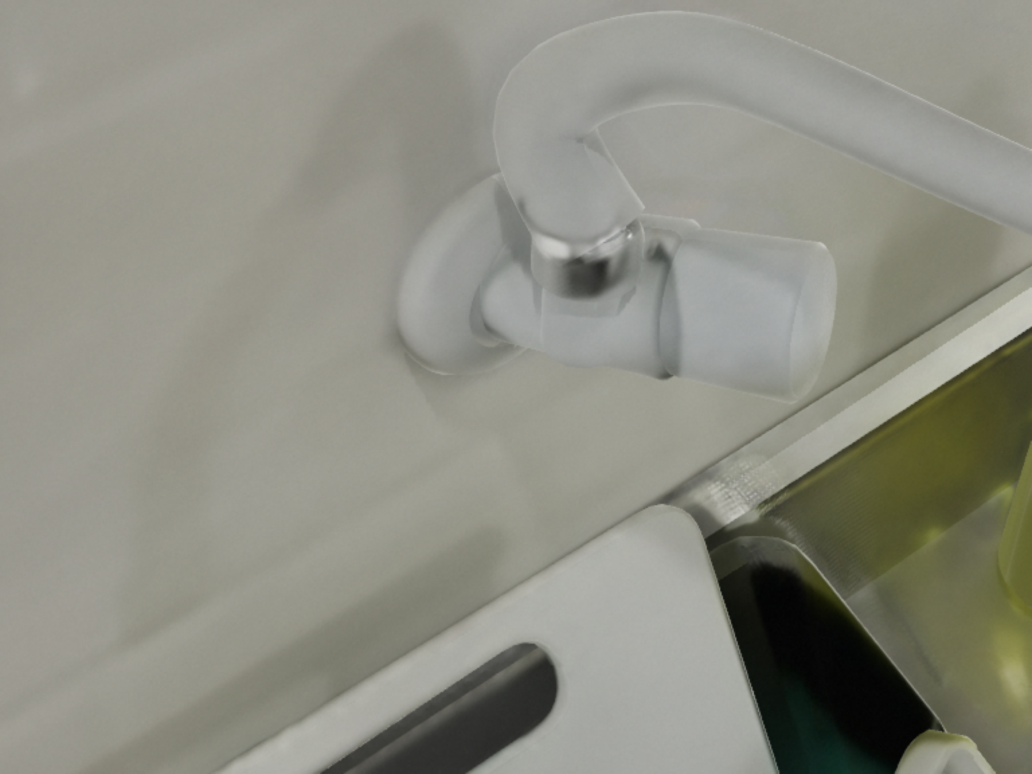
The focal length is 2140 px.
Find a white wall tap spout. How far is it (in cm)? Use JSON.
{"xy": [548, 152], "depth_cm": 49.3}
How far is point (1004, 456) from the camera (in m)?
0.82
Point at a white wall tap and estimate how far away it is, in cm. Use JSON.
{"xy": [571, 313], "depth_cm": 51.8}
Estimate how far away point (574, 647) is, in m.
0.61
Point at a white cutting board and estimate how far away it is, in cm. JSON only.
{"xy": [625, 599], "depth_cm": 62.4}
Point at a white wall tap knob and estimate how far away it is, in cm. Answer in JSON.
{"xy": [750, 313], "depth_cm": 50.7}
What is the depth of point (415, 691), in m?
0.58
